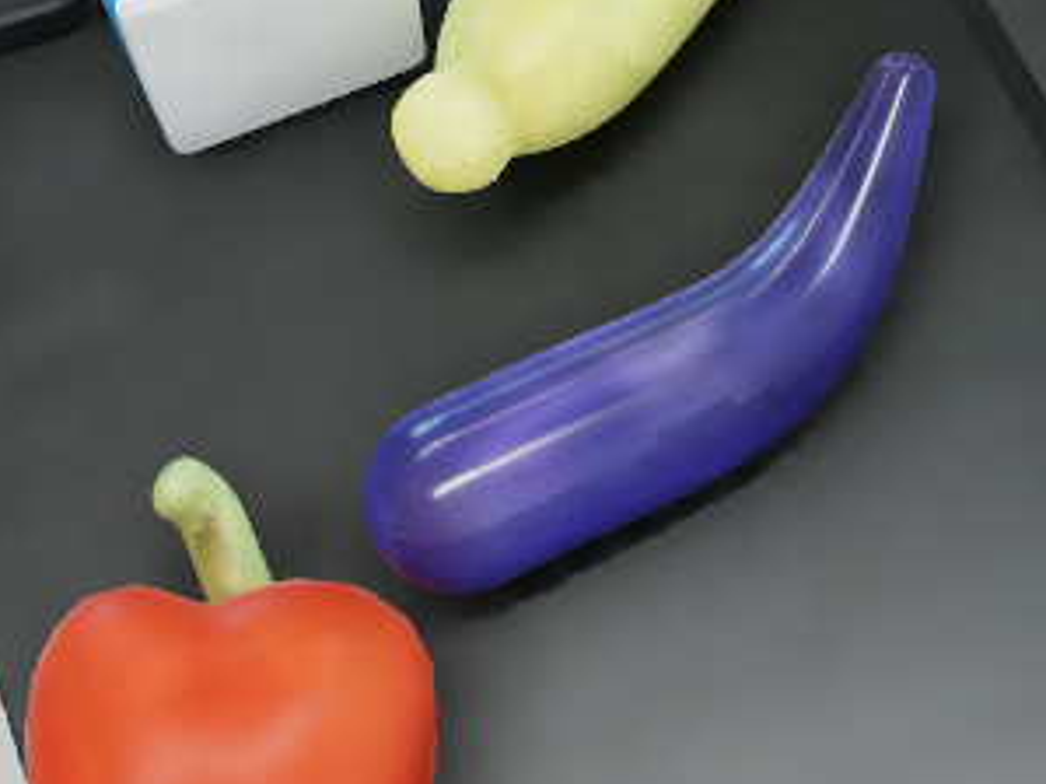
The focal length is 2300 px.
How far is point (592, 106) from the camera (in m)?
0.31
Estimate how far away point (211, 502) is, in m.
0.27
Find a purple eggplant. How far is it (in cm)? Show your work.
Pixel: (470, 526)
Edge pixels: (398, 572), (915, 184)
Span in the image = √((915 - 398)² + (572 - 184)²) = 646 px
True span ≈ 8.4 cm
Distance = focal length × true span / span in the image = 2300 × 8.4 / 646 = 29.9 cm
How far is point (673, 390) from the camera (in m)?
0.29
